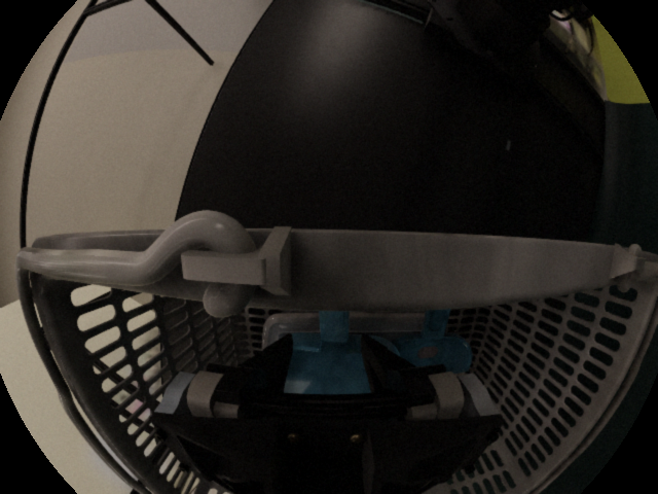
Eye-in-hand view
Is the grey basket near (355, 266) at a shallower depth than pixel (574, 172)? Yes.
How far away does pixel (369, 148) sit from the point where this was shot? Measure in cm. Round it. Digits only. 28
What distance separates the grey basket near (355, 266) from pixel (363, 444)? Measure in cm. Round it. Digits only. 7
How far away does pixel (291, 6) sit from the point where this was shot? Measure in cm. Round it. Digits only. 24
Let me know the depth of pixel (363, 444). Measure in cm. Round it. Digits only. 7
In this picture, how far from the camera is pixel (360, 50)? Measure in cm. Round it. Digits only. 25
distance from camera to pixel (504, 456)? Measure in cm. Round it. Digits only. 18
